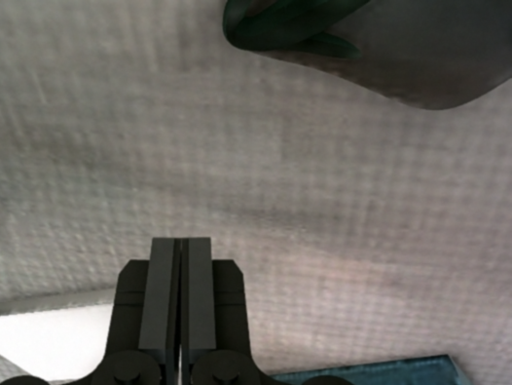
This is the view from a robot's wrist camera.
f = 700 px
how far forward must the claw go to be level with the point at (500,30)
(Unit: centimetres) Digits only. 9.0
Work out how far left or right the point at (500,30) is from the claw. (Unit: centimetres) right 9.9
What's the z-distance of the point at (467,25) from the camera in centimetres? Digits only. 21.8
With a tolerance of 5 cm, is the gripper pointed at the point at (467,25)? No.
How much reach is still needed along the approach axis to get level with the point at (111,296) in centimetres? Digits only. 17.8
